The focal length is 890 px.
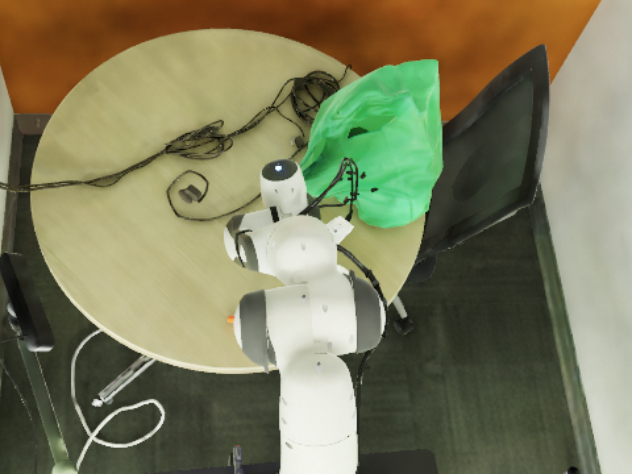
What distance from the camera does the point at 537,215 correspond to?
9.776ft

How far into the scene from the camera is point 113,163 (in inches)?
80.95

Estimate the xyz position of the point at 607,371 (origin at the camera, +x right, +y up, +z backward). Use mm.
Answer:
(819, -379, -2501)

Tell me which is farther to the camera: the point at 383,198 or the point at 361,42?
the point at 361,42

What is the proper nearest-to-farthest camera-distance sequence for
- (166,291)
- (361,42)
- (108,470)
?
(166,291) → (108,470) → (361,42)

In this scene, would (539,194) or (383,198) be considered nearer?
(383,198)

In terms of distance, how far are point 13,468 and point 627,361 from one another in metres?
1.680

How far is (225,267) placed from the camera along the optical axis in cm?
197.5

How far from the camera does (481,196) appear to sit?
2.143 m

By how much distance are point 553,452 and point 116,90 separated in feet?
5.335

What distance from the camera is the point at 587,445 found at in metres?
2.618

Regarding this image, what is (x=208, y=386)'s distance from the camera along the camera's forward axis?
260.7 cm

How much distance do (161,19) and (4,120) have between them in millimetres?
591

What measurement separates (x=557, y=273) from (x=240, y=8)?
1.277 meters

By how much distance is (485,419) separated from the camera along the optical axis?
2672 mm

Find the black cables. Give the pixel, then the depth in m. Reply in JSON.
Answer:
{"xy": [202, 134], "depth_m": 2.092}

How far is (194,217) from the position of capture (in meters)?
2.021

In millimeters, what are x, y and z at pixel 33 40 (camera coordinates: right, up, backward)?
(-790, 551, -2516)
